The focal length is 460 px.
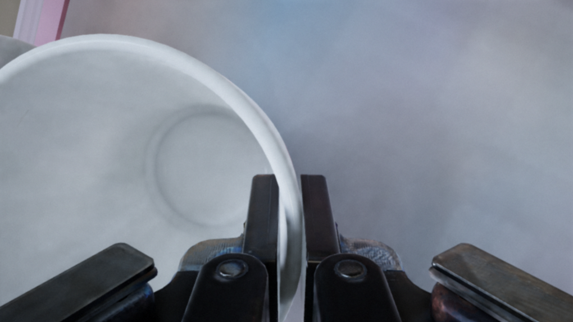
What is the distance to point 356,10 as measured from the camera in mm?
196

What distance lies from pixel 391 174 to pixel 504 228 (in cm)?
5.5

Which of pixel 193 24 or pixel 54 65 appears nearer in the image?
pixel 54 65

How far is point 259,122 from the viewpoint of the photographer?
0.099 m

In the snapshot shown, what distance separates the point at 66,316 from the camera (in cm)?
6.2

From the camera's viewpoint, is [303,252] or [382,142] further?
[382,142]

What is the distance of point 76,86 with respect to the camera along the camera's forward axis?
0.412 feet

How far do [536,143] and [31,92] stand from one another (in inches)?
7.47

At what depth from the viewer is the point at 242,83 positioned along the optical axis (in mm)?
207

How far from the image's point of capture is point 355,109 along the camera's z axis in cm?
20.4

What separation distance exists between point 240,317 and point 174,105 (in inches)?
4.63

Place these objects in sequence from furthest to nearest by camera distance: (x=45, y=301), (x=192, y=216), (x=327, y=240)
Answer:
(x=192, y=216) > (x=327, y=240) > (x=45, y=301)

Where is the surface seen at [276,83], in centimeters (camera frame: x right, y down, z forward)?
(-0.4, -3.5, 20.5)

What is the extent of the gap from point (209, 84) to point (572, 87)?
0.166m

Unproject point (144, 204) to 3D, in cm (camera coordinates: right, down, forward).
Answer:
(-5.6, 1.7, 18.1)

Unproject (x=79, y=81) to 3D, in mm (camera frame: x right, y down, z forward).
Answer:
(-55, -21, 124)

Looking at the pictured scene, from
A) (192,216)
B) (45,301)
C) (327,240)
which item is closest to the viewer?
(45,301)

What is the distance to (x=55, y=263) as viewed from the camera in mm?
141

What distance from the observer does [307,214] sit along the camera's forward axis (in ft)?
0.324

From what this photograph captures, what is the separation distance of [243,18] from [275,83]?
3.1cm

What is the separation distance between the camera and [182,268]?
0.284 ft

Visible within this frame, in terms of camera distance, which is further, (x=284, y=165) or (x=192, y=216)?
(x=192, y=216)
